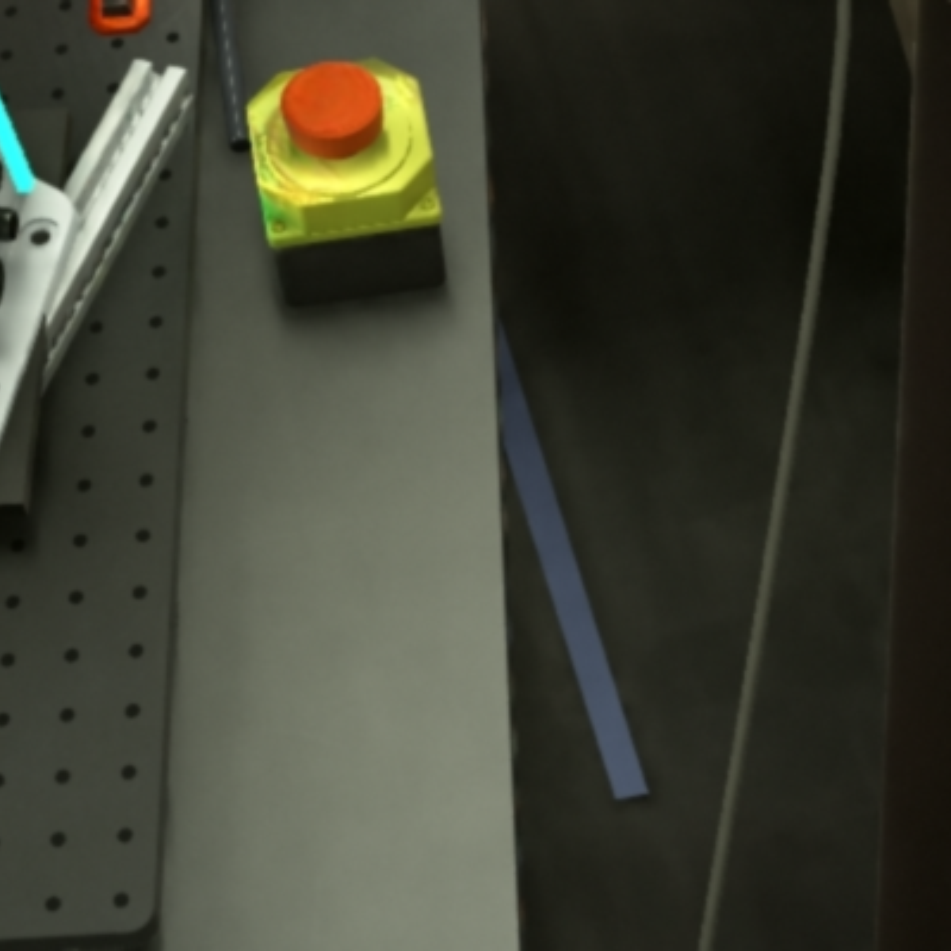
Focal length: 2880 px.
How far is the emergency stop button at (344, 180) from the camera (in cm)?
115.5
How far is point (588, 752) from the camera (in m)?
2.080
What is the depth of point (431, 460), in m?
1.157
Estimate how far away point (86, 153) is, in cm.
122.0
